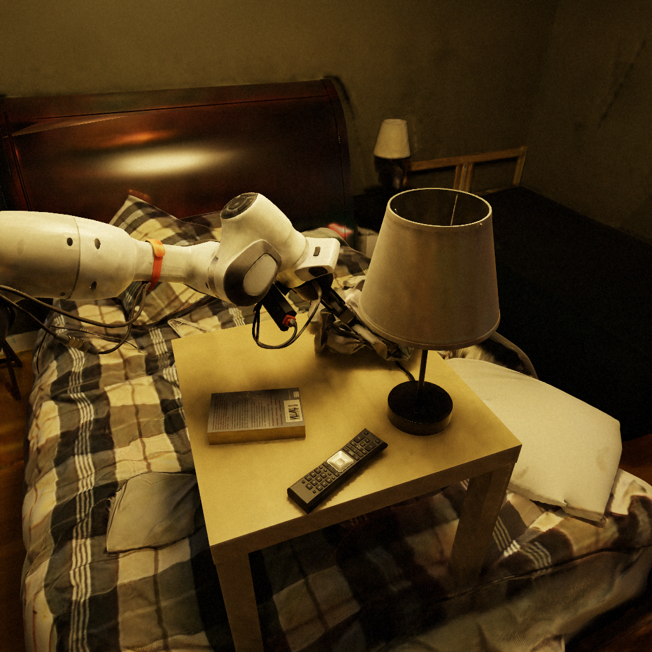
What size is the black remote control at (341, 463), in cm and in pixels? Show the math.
Physical span: about 17.9 cm
Endpoints: (296, 502), (375, 435)
Span in the image = sqrt((375 - 296)^2 + (502 - 435)^2) = 104 px
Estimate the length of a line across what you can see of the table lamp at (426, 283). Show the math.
Physical span: about 42.4 cm
Endpoints: (419, 188), (438, 432)
Span in the image = sqrt((438 - 419)^2 + (432 - 188)^2) = 245 px
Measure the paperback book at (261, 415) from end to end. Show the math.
Physical span: about 17.0 cm
Endpoints: (208, 419), (303, 412)
Span in the image = sqrt((303 - 208)^2 + (419 - 412)^2) = 95 px
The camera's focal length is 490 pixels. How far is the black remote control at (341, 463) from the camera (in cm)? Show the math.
Depth = focal length * physical span / span in the image = 490 * 17.9 / 104 = 84.3 cm
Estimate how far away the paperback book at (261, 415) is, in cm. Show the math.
Depth = focal length * physical span / span in the image = 490 * 17.0 / 95 = 87.7 cm
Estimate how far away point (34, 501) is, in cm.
132.5
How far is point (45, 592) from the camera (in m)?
1.04
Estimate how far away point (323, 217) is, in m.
2.69
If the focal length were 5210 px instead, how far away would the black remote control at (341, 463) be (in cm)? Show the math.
Depth = focal length * physical span / span in the image = 5210 * 17.9 / 104 = 896.7 cm
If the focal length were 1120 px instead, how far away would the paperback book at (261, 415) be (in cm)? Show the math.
Depth = focal length * physical span / span in the image = 1120 * 17.0 / 95 = 200.4 cm
